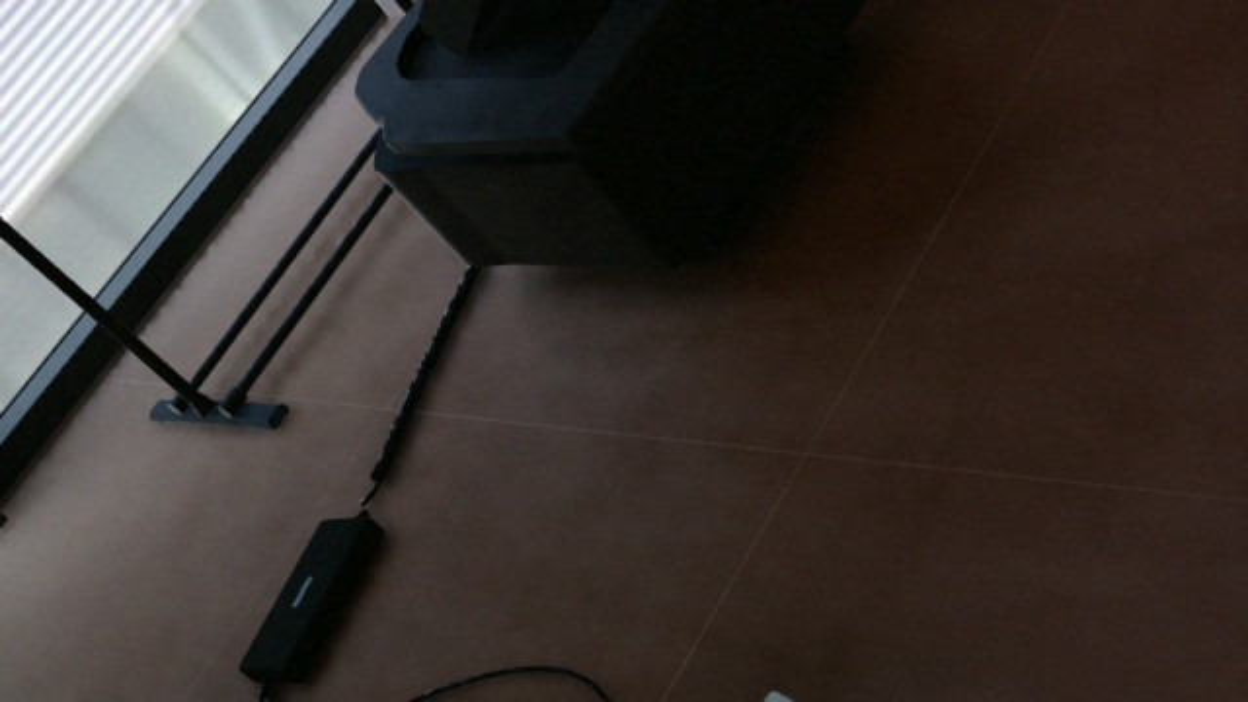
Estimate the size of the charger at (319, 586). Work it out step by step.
Physical size ≈ 25.3 cm
Edges: (259, 694), (363, 509)
Size in the image = √((363 - 259)² + (694 - 509)²) = 212 px
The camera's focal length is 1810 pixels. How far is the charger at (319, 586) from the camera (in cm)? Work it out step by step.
Depth = focal length · physical size / size in the image = 1810 · 25.3 / 212 = 216.0 cm
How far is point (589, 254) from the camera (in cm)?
204.4
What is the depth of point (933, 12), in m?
2.146
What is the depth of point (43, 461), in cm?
294.1
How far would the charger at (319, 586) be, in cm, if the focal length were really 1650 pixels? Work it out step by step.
Depth = focal length · physical size / size in the image = 1650 · 25.3 / 212 = 196.9 cm
